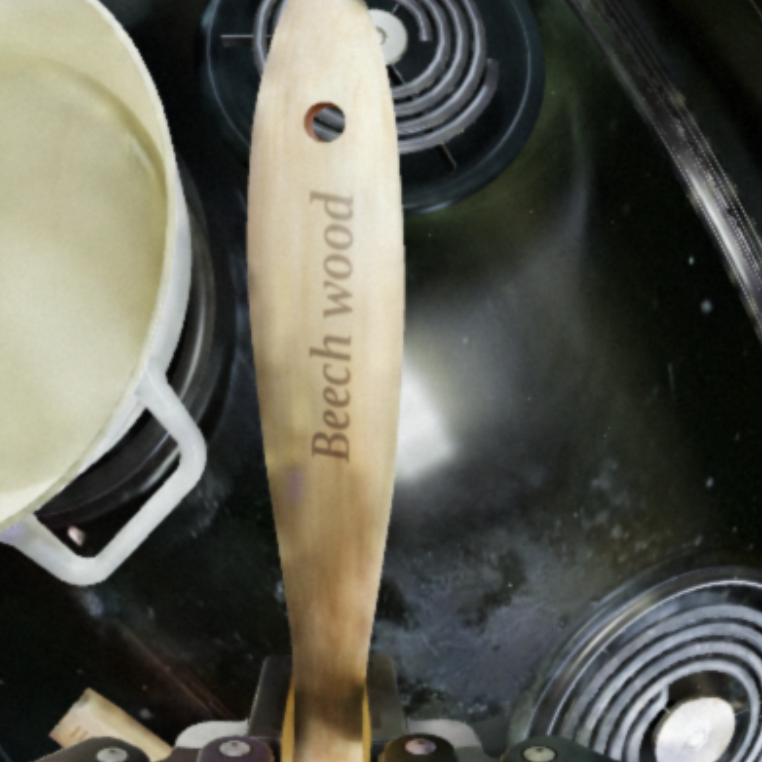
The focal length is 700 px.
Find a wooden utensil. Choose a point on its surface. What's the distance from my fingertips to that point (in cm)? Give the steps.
Where the fingertips would meet: at (327, 697), depth ≈ 13.9 cm
Wooden utensil: at (345, 476), depth ≈ 10.3 cm
Forward = object depth − fingertip depth = 10.3 − 13.9 = -3.6 cm
Right of the fingertips ≈ 0.3 cm
Down from the fingertips ≈ -6.0 cm
Total distance = √(forward² + right² + down²) = √((-3.6)² + 0.3² + (-6.0)²) = 7.0 cm
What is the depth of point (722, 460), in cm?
35.4
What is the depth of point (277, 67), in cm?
9.3
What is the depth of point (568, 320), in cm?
35.7
